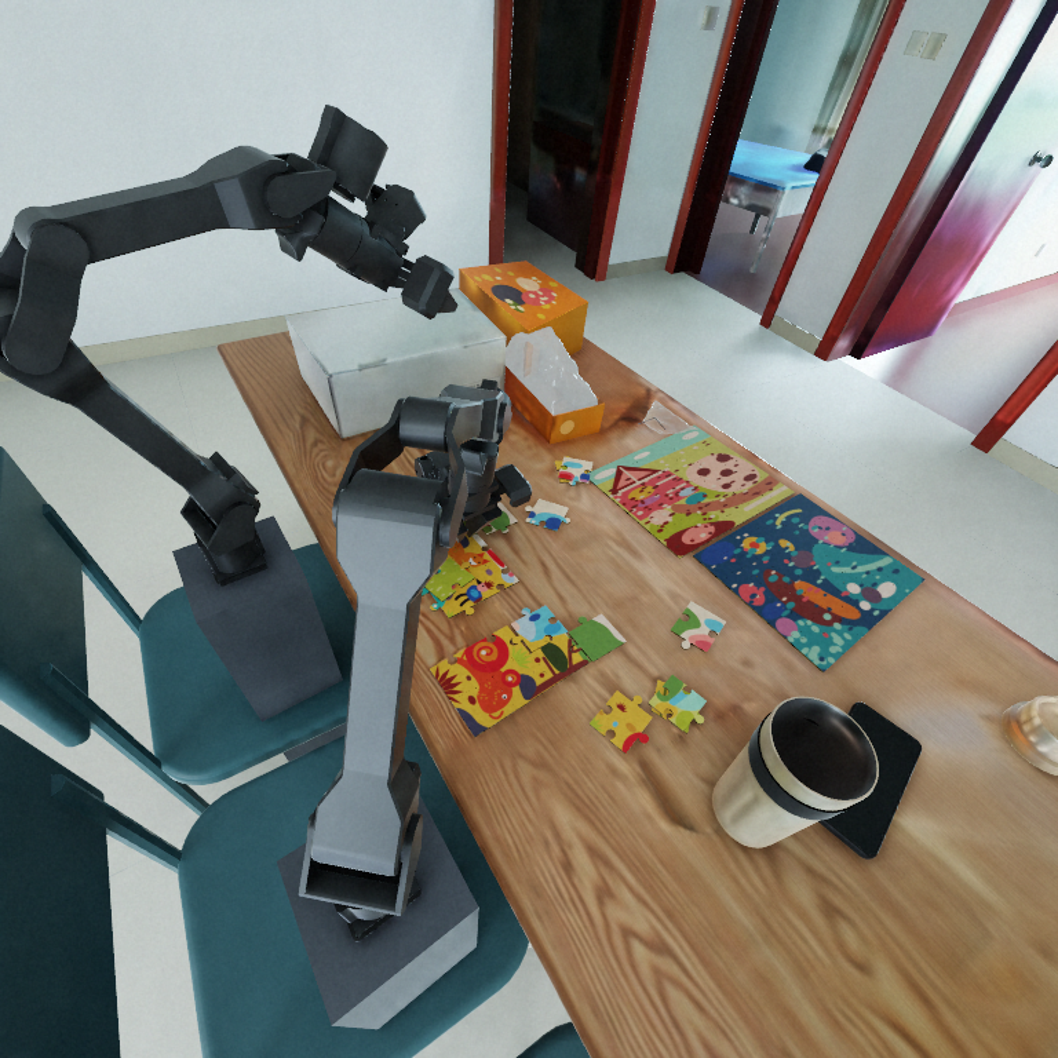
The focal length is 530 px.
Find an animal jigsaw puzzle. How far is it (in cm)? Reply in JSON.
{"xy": [495, 695], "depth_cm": 63.5}
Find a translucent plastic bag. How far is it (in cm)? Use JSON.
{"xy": [536, 368], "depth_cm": 99.0}
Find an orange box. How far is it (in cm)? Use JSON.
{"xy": [542, 422], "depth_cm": 98.7}
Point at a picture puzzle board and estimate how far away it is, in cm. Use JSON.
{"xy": [810, 543], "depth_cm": 85.6}
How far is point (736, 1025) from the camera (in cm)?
45.0
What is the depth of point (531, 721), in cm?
62.0
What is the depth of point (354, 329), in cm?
97.1
